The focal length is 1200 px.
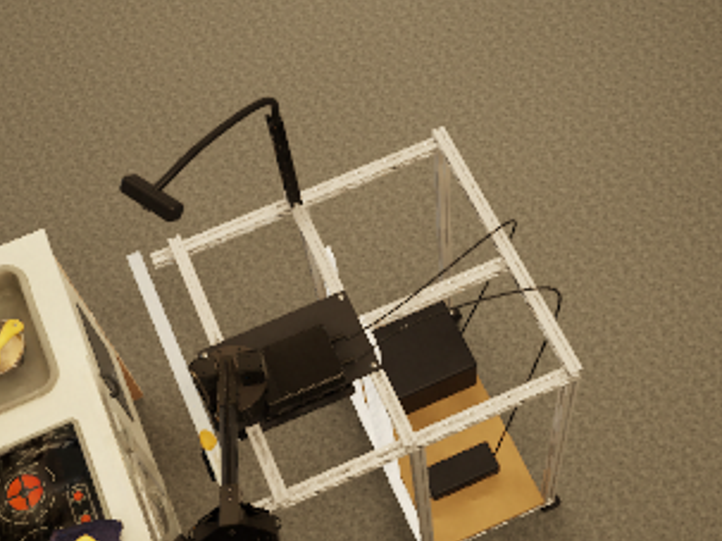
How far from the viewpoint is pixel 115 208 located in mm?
2728

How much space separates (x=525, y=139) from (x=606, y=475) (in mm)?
799

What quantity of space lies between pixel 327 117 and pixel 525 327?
0.696 meters

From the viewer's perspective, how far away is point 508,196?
8.727 feet

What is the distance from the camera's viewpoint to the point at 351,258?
8.594ft

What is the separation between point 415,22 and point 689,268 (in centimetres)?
89.4

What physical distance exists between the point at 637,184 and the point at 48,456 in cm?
147.5

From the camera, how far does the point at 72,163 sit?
2.796 meters

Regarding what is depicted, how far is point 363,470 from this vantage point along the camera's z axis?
167.7cm

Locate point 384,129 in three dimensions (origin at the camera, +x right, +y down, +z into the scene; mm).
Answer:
(55, -324, 2768)

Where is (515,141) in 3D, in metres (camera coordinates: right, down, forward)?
(0.351, -0.291, 2.724)

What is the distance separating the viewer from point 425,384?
2266 mm

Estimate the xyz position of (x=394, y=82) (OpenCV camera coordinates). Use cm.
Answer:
(7.8, -44.3, 282.8)

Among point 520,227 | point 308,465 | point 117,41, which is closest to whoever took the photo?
point 308,465

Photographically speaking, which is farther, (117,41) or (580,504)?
(117,41)

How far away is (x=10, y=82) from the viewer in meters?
2.921

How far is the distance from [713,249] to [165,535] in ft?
4.458

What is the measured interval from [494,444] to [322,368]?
0.714 m

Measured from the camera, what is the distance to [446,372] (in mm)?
2273

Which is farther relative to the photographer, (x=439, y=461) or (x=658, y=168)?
(x=658, y=168)

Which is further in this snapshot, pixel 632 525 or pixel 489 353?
pixel 489 353

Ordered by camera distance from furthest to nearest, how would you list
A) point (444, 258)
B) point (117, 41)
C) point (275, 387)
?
point (117, 41)
point (444, 258)
point (275, 387)

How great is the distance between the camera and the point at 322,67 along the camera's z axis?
2.864m
